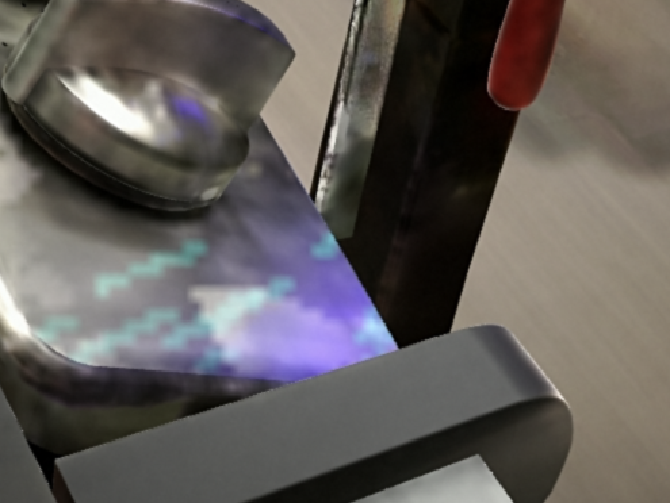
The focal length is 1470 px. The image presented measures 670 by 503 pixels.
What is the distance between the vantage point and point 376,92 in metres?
0.55

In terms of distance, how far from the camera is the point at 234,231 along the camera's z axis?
0.31 m

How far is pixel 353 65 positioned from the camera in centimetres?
53.2

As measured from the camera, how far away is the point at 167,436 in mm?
232

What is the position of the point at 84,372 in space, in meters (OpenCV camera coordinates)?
(-0.039, 0.019, 0.239)

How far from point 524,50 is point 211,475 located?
14.41 inches

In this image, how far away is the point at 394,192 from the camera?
0.72 m

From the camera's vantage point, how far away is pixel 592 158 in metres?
1.82

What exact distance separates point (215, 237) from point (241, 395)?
0.05m

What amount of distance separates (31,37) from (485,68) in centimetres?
41.0

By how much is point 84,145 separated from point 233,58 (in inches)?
1.48

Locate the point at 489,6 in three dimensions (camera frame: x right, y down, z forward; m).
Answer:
(0.068, -0.109, 0.647)

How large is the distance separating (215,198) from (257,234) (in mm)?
13

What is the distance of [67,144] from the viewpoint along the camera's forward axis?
0.28m

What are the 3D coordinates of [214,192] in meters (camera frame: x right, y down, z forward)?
(-0.024, -0.012, 0.301)

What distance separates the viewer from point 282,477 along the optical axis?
0.752ft

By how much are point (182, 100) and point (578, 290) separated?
54.37 inches

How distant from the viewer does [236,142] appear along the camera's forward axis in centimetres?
30.4

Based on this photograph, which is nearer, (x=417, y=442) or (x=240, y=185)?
(x=417, y=442)
